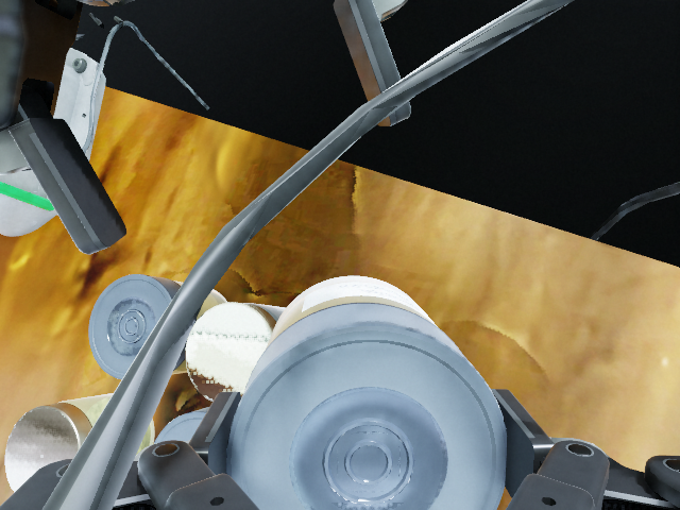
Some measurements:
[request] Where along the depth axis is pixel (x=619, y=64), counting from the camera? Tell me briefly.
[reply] The range from the camera to pixel (x=619, y=64) is 100.3 centimetres.
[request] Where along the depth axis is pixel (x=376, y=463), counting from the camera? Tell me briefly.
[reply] The range from the camera to pixel (x=376, y=463) is 13.2 centimetres.
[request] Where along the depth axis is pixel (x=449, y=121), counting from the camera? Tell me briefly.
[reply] The range from the camera to pixel (x=449, y=121) is 110.5 centimetres.
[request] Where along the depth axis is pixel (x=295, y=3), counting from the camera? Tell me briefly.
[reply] The range from the camera to pixel (x=295, y=3) is 126.8 centimetres.
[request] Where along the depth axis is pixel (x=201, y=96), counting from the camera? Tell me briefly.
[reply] The range from the camera to pixel (x=201, y=96) is 133.5 centimetres.
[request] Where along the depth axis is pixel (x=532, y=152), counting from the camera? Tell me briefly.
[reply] The range from the camera to pixel (x=532, y=152) is 104.0 centimetres.
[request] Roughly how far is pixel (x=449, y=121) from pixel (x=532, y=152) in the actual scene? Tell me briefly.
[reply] Straight-line distance, pixel (x=449, y=121) to pixel (x=532, y=152): 20.1 centimetres.
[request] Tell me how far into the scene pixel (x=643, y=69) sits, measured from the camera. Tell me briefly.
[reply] From the lens, pixel (x=643, y=69) is about 98.7 centimetres away.
